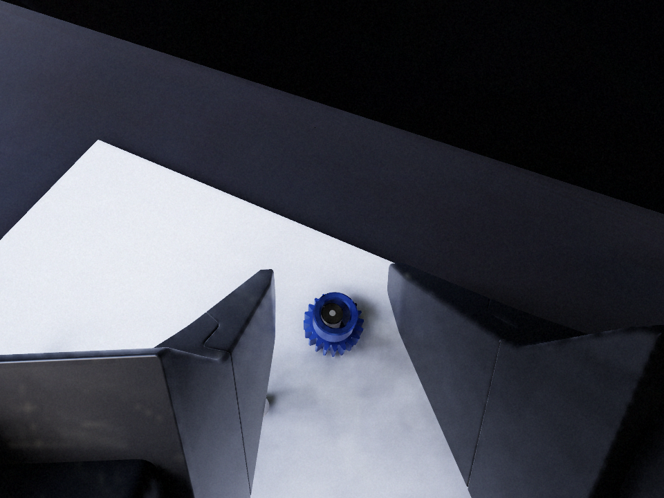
Check the wrist cam and decide if the hand goes up or down to aim at the small blue gear located at x=347, y=337.
down
Is the gripper's aim off the surface at x=524, y=281 by no more than 4.9 cm? Return a boolean.
False
The small blue gear located at x=347, y=337 is how far from the camera, in cm?
13.0
Could you tell me how far to the left or right the small blue gear located at x=347, y=337 is from the fingers, in cm? Use signs: + is right.
+0.8
